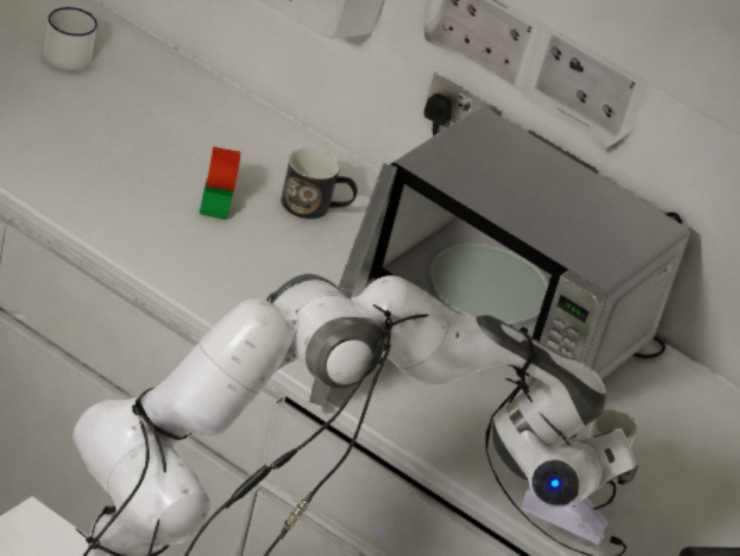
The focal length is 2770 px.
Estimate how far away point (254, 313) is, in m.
3.840
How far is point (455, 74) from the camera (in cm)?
476.9
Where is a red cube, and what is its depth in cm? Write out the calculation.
Position in the image: (218, 175)
Opposite edges: (220, 188), (227, 149)
Apparent span = √((227 − 220)² + (188 − 149)²) = 40 px
True span ≈ 6.8 cm
Distance from the camera = focal length × true span / apparent span = 2770 × 6.8 / 40 = 470.9 cm
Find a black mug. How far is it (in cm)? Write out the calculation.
Position in the image: (312, 178)
Opposite edges: (284, 178), (357, 192)
Apparent span = √((357 − 284)² + (192 − 178)²) = 74 px
True span ≈ 12.7 cm
Distance from the camera = focal length × true span / apparent span = 2770 × 12.7 / 74 = 475.4 cm
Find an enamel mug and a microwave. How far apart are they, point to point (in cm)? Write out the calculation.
Enamel mug: at (66, 30), depth ≈ 505.5 cm
Microwave: at (432, 204), depth ≈ 469.3 cm
Gap in the image plane ≈ 73.7 cm
Depth gap = 505.5 − 469.3 = 36.2 cm
Total distance = √(gap in the image plane² + depth gap²) = √(73.7² + 36.2²) = 82.1 cm
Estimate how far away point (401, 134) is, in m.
4.899
